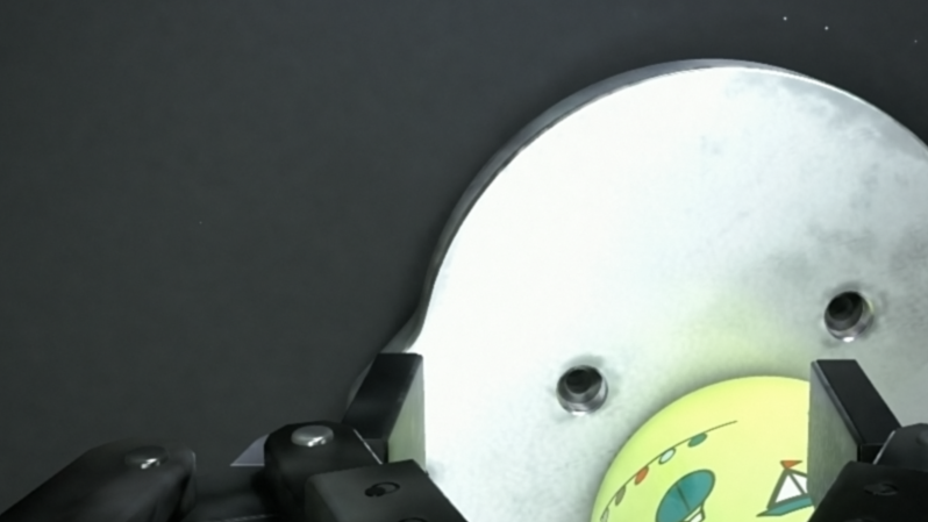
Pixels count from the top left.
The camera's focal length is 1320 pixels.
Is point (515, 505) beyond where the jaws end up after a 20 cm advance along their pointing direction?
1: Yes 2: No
2
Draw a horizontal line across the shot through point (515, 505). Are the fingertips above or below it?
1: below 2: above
2
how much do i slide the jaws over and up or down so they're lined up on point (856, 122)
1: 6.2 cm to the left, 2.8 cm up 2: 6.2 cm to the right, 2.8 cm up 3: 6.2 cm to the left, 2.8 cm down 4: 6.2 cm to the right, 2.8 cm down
2
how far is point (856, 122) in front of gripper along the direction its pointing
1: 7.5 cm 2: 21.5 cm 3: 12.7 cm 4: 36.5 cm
3
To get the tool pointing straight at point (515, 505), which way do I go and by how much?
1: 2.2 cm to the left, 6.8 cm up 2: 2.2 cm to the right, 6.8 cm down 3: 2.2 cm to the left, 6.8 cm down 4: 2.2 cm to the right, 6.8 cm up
3
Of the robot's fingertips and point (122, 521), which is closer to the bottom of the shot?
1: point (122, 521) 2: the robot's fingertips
1
